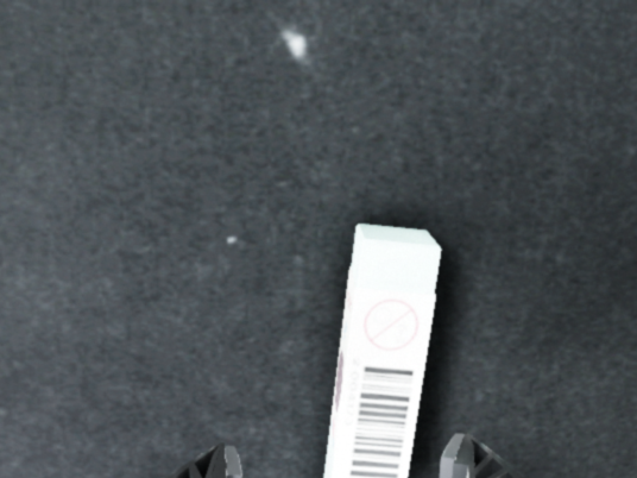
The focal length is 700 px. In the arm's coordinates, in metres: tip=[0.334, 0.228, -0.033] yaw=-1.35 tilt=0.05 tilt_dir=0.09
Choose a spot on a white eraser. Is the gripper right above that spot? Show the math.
White eraser: at (392, 334)
Where the gripper would land: (338, 422)
Offset right in the picture ≈ 0.009 m
Offset up in the picture ≈ 0.018 m
Picture right, in the arm's axes = (cos(yaw), sin(yaw)) = (cos(-1.35), sin(-1.35)) = (0.219, -0.976)
Picture up, in the arm's axes = (-sin(yaw), cos(yaw)) = (0.976, 0.219)
Move = offset right * picture right + offset up * picture up = 0.009 * (0.219, -0.976) + 0.018 * (0.976, 0.219) = (0.020, -0.005) m
New position = tip + move = (0.334, 0.228) + (0.020, -0.005) = (0.354, 0.223) m
Length of the move = sqrt(0.020^2 + (-0.005)^2) = 0.021 m
Lined up (within 0.02 m)? 0.021 >= 0.02, so no
